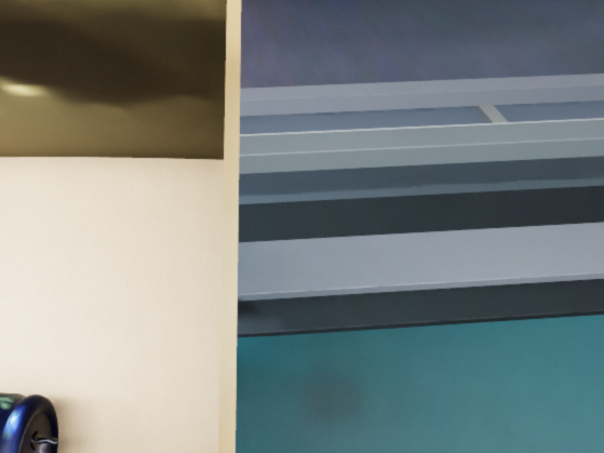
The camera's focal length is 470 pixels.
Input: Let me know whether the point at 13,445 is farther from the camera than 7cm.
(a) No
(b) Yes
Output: b
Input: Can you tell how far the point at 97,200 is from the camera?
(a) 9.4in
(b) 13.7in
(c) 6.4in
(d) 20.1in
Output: c
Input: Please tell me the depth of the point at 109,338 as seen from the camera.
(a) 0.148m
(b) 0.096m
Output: a
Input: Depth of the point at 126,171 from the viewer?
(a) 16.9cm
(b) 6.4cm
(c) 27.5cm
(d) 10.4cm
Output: a
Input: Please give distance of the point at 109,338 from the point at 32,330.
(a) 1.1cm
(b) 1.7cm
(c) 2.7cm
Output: c
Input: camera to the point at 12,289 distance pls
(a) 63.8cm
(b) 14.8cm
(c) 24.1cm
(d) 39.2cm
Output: b
